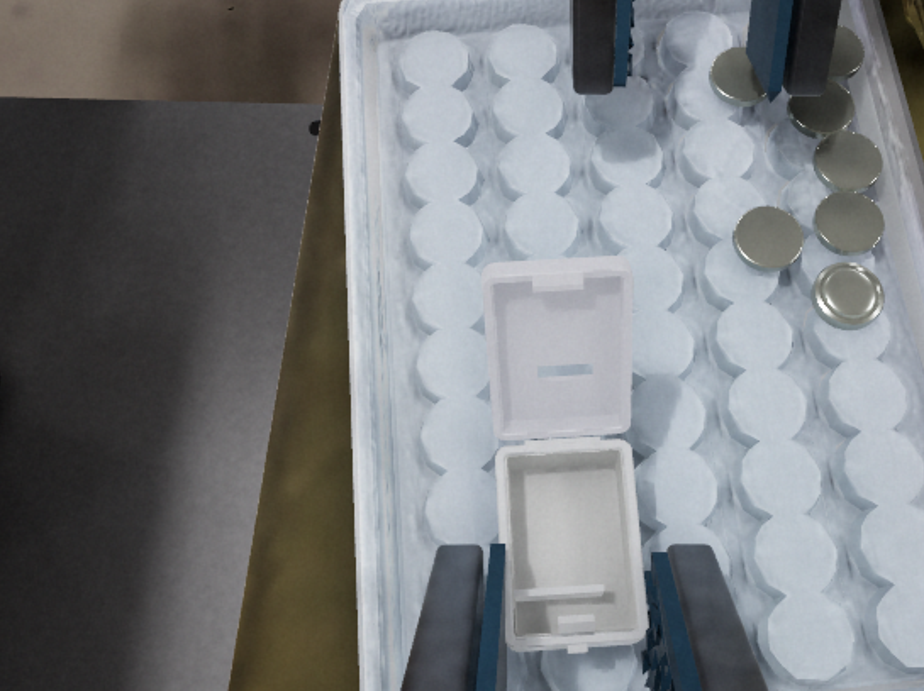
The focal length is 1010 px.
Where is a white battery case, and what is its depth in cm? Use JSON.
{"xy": [563, 495], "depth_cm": 14.4}
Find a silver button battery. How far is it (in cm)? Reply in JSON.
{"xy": [772, 237], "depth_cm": 16.4}
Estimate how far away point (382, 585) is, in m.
0.143
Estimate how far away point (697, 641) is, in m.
0.110
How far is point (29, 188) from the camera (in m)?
0.681
